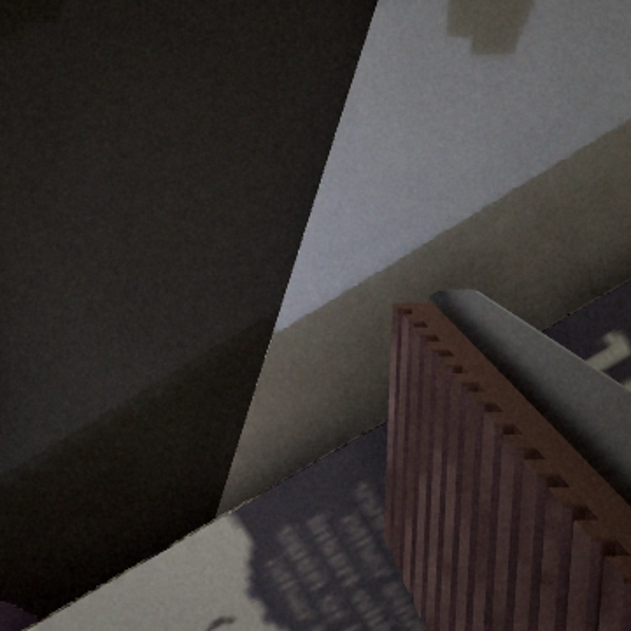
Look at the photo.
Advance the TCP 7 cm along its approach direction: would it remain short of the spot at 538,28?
no
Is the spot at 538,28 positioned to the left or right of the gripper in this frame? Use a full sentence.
To center on the spot at 538,28, the arm must translate right.
